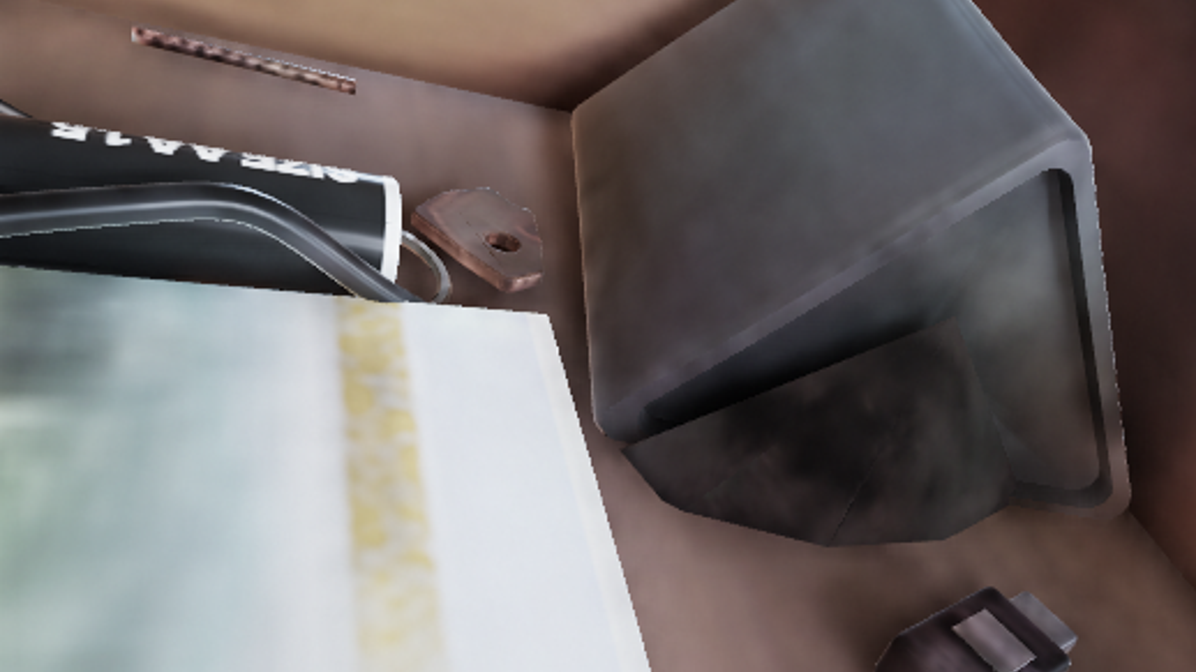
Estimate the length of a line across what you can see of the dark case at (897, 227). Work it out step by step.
True size ≈ 6.1 cm
Opposite edges: (582, 264), (1096, 205)
Size in the image = sqrt((1096 - 582)^2 + (264 - 205)^2) = 517 px
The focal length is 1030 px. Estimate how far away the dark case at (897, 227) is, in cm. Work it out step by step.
Depth = focal length * true size / size in the image = 1030 * 6.1 / 517 = 12.2 cm
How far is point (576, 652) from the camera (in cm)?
8.0
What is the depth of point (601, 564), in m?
0.09
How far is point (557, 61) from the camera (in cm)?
17.4
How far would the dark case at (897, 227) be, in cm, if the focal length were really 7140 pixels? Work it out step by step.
Depth = focal length * true size / size in the image = 7140 * 6.1 / 517 = 84.2 cm
